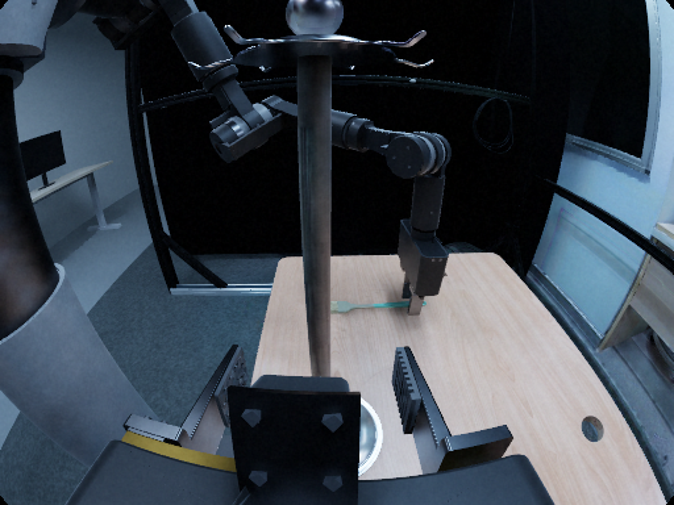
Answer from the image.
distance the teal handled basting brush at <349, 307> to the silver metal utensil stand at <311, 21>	475 mm
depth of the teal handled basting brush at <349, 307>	529 mm
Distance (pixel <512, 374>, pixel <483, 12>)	1689 mm
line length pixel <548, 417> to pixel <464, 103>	1609 mm
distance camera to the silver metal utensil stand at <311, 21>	107 mm
